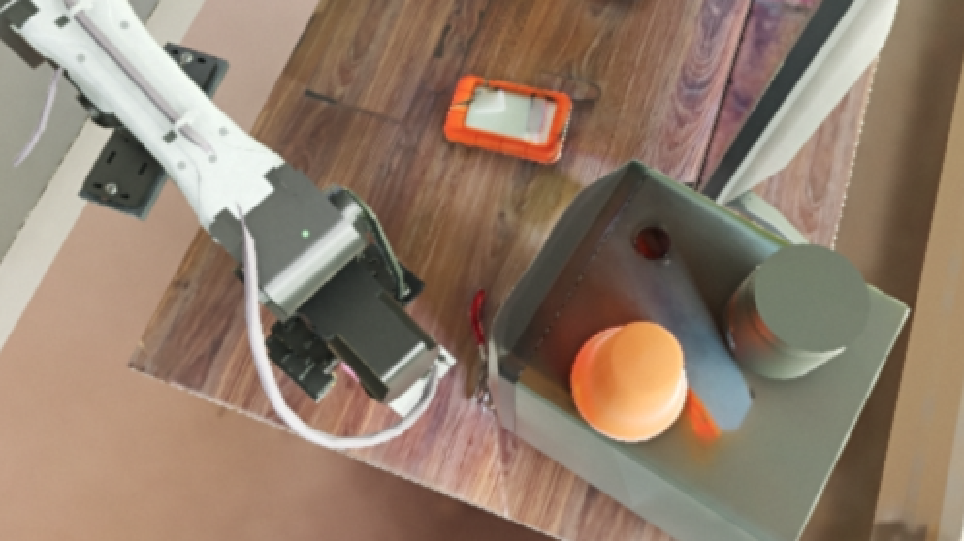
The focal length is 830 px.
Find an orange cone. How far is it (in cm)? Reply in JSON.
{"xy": [635, 355], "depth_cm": 47.4}
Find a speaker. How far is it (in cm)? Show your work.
Pixel: (772, 462)
Edge pixels: (521, 277), (841, 450)
Apparent size = √((841 - 521)² + (450 - 277)²) = 364 px
Real size ≈ 23.7 cm
Distance = focal length × real size / apparent size = 830 × 23.7 / 364 = 54.0 cm
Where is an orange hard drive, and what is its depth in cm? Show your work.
Pixel: (501, 128)
Edge pixels: (452, 105), (565, 131)
Apparent size = √((565 - 452)² + (131 - 105)²) = 116 px
Real size ≈ 12.9 cm
Distance = focal length × real size / apparent size = 830 × 12.9 / 116 = 92.3 cm
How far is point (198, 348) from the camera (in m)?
0.854
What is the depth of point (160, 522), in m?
1.529
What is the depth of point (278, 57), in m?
1.890
